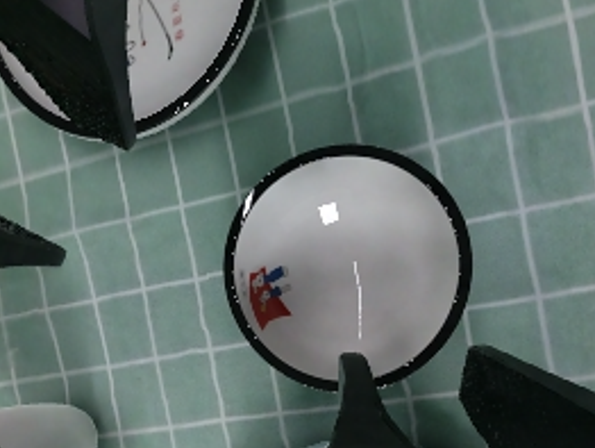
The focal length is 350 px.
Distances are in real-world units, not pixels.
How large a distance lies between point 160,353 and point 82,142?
0.501 ft

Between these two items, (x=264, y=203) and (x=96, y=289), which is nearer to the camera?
(x=264, y=203)

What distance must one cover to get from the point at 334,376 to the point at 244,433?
0.093 metres

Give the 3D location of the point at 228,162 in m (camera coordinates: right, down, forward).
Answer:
(-0.044, -0.033, 0.233)

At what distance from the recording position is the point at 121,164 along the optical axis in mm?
246

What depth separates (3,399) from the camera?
0.235 metres

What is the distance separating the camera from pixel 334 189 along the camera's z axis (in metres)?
0.194

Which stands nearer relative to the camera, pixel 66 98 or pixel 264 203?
pixel 66 98

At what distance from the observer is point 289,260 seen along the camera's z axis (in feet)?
0.662

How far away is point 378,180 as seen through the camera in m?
0.183

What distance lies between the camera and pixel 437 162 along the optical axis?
0.692 ft

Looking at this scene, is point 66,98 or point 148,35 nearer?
point 66,98

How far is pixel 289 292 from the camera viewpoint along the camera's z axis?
198 mm

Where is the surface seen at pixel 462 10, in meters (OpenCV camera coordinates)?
(0.089, -0.109, 0.223)

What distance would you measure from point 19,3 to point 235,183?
0.150 meters

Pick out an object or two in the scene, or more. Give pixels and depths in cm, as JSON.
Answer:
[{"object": "white bowl", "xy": [323, 212], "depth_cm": 20.1}]

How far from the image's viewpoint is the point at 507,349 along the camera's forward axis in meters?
0.187

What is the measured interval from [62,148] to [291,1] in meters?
0.178
